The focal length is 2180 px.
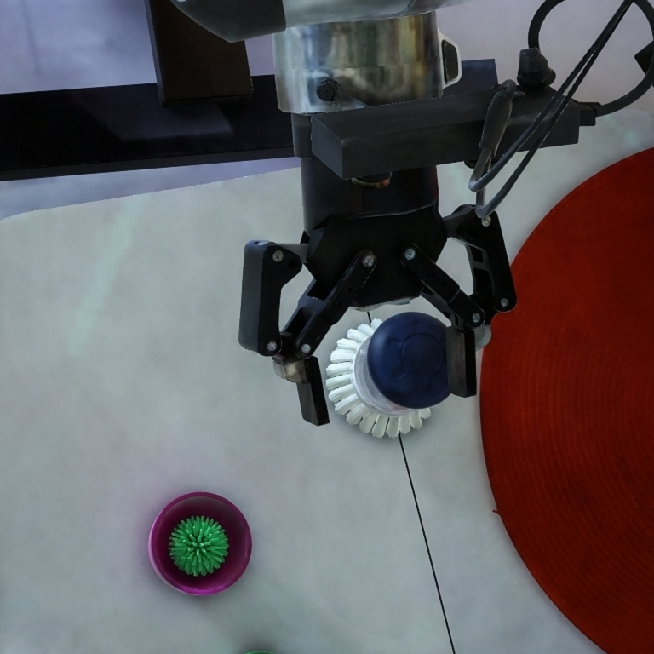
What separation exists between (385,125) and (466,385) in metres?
0.19

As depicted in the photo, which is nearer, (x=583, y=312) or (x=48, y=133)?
(x=583, y=312)

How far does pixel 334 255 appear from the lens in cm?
115.5

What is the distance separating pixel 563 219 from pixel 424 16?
1.031 ft

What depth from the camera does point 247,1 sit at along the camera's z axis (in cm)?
99.5

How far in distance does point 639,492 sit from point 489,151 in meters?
0.41

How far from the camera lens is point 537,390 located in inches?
54.36

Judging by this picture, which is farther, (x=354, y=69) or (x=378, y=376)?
(x=378, y=376)

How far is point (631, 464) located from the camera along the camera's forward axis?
1388 mm

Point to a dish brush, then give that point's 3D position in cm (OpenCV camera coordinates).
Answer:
(380, 380), at (3.1, 3.1, 128.0)

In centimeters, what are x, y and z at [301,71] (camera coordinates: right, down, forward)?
(-1.3, -13.2, 112.4)

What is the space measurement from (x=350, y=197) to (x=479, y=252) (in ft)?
0.35

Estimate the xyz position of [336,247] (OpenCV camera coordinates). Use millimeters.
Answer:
(5, -42, 1155)

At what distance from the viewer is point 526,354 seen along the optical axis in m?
1.38

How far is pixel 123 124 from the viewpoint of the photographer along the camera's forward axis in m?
1.98

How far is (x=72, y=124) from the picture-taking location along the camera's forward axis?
77.61 inches

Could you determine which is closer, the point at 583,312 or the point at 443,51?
the point at 443,51

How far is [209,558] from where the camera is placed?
4.154 feet
